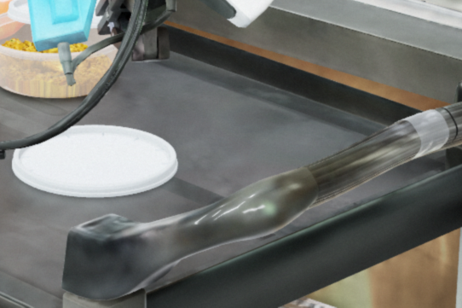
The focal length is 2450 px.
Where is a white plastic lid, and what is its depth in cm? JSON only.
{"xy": [83, 163], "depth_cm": 176.8}
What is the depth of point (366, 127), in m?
1.850
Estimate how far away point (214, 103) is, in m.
1.895
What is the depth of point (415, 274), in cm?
200.8
